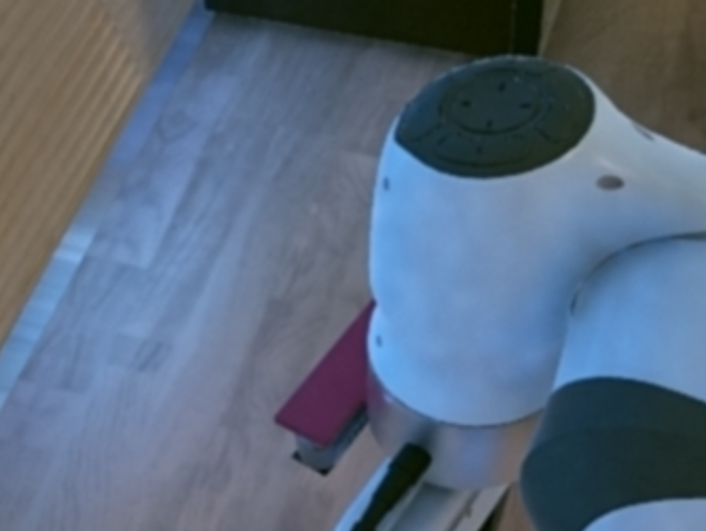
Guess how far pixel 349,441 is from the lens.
65.3 centimeters
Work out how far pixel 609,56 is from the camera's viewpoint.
121.6 centimeters
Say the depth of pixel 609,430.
45.4 centimeters
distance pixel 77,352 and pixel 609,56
51.4 centimeters
